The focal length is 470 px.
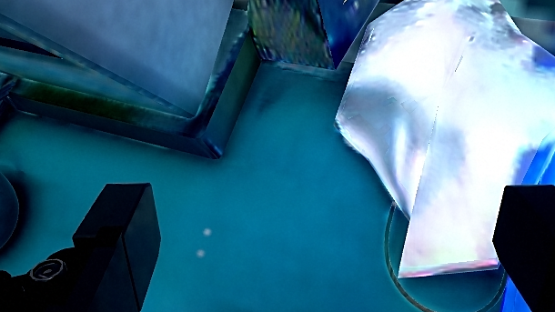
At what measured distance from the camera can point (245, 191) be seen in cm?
24.0

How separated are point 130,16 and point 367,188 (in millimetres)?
128

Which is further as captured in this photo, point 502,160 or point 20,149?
point 20,149

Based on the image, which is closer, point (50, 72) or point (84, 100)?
point (50, 72)

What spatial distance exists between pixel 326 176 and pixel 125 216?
0.160 meters

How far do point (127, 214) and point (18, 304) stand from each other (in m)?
0.021

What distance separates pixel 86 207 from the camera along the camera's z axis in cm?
26.0

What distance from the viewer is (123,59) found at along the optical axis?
176 millimetres

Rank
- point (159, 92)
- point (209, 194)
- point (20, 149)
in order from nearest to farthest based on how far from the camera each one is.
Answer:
point (159, 92) → point (209, 194) → point (20, 149)

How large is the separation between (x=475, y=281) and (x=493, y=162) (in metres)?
0.052

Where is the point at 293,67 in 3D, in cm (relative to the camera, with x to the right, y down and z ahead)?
(0.9, -4.9, 26.4)

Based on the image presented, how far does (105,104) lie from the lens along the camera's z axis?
9.81 inches

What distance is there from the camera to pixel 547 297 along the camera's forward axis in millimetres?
82

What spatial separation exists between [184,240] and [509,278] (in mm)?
147

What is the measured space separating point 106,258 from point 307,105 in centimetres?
19.1

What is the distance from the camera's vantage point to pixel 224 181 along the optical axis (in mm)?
245

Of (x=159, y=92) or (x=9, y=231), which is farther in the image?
(x=9, y=231)

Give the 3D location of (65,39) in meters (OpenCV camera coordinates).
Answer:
(-0.068, -0.037, 0.151)

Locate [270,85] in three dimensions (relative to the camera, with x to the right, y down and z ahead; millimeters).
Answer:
(-4, -40, 263)

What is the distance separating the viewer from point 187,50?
213mm

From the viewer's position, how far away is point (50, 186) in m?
0.273

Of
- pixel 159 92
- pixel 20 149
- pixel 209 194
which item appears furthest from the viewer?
pixel 20 149

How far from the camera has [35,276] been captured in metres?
0.066
